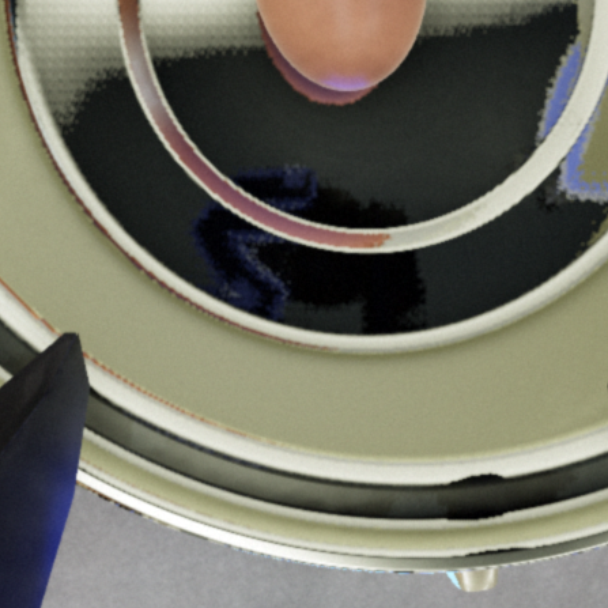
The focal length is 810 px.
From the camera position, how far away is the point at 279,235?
0.228m

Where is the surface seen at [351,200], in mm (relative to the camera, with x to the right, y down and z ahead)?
(14, -29, 231)

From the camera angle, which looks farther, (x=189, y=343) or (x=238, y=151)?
(x=238, y=151)

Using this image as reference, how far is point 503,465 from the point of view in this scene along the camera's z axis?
15.5cm

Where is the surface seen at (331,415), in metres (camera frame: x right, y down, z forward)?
(0.006, 0.025, 0.179)

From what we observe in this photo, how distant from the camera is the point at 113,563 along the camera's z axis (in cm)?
28.6

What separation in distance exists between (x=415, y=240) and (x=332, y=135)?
38 millimetres

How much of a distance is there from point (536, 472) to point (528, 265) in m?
0.091

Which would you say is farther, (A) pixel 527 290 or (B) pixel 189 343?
(A) pixel 527 290

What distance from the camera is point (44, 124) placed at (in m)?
0.220

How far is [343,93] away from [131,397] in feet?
0.379

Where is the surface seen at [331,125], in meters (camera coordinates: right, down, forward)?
(0.008, -0.050, 0.227)

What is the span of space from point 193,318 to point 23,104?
73 millimetres

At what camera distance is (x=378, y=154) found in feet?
0.751

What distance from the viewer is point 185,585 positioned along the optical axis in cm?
28.8

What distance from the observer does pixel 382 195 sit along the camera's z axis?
0.231 metres

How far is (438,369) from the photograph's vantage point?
0.705 feet

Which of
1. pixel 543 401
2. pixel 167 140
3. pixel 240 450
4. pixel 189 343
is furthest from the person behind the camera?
pixel 167 140

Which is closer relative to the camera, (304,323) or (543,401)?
(543,401)

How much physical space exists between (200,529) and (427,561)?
0.135 ft

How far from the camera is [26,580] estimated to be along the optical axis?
94 mm

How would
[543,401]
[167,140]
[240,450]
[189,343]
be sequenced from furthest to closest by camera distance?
[167,140], [189,343], [543,401], [240,450]

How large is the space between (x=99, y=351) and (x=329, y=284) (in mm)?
89
